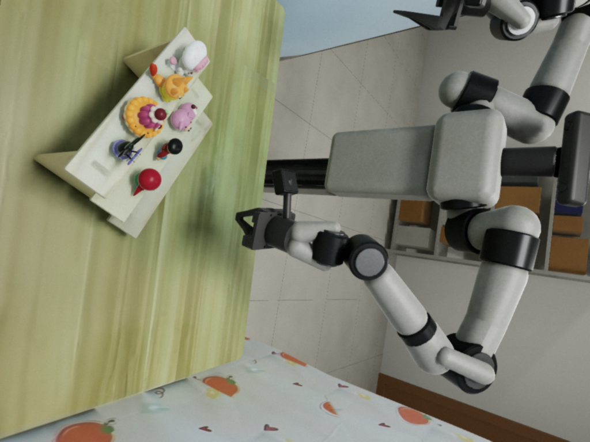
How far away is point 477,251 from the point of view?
2.354 feet

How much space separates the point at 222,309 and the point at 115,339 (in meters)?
0.269

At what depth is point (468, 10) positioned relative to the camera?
569 mm

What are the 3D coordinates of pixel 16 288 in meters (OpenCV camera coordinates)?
(-0.434, 0.106, 0.547)

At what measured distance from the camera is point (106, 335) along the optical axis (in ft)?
2.180

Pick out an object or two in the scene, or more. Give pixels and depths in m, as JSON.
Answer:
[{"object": "pink animal figurine", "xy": [184, 123], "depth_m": 0.600}, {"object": "red headed figurine", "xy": [149, 177], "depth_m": 0.540}, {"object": "boy figurine", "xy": [162, 153], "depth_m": 0.577}, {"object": "spiky crowned figurine", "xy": [179, 88], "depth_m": 0.513}, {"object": "white figurine", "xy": [196, 52], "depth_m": 0.523}]

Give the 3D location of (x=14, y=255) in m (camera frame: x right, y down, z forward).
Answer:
(-0.433, 0.053, 0.541)

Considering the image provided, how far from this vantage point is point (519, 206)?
2.084ft

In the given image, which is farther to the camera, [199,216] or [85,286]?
[199,216]

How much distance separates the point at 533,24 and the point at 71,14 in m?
0.752

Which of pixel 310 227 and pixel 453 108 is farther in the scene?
pixel 453 108

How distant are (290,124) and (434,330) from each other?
6.037 feet

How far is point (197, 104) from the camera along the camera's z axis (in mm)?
656

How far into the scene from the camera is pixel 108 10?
0.620 metres

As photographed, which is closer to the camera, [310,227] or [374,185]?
[310,227]

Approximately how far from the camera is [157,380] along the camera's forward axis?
2.493 ft

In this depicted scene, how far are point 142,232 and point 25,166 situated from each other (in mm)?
223

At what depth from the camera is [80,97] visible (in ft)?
1.957
